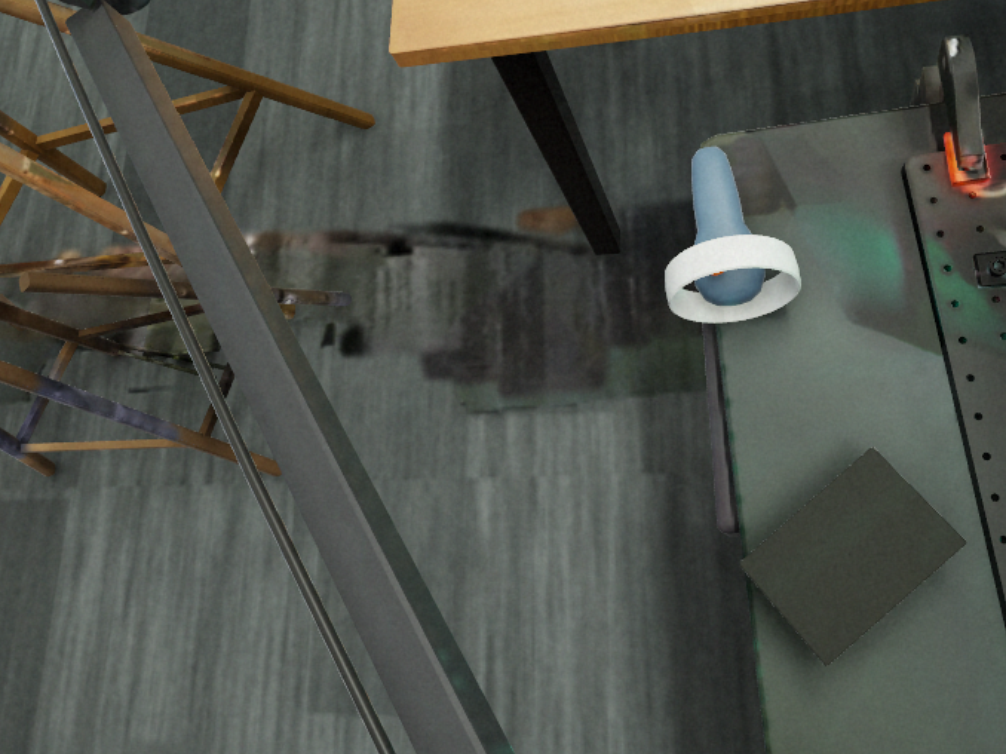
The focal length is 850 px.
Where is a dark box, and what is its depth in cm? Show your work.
Location: (893, 554)
Opposite edges: (782, 615), (919, 494)
Span in pixels = √((919 − 782)² + (615 − 494)²) = 183 px
True span ≈ 10.9 cm
Depth = focal length × true span ÷ span in pixels = 850 × 10.9 ÷ 183 = 50.6 cm
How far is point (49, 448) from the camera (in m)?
1.40
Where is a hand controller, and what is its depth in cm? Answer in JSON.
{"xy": [733, 259], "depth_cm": 54.3}
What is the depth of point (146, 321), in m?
1.43
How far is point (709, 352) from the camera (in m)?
0.65
